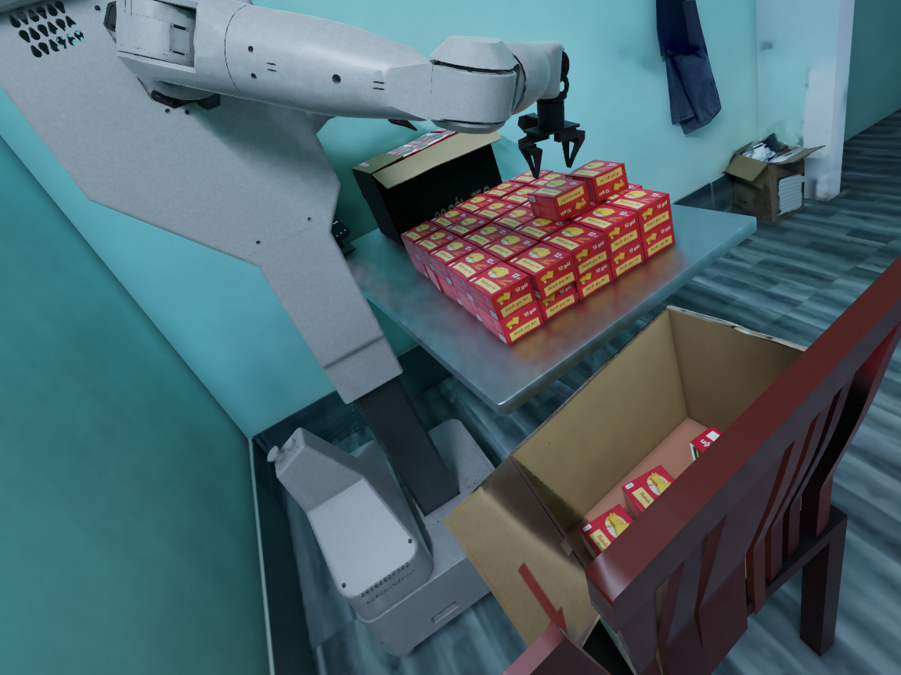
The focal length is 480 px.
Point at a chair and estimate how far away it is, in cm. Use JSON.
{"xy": [726, 504], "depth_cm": 38.7}
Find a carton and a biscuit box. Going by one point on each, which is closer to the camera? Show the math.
Carton: at (769, 201), depth ≈ 247.2 cm
Biscuit box: at (551, 199), depth ≈ 106.8 cm
Compare the depths: 106.8 < 247.2
Closer to the camera: biscuit box
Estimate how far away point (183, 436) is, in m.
1.426
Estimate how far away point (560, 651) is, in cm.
33.9
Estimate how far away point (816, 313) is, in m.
1.905
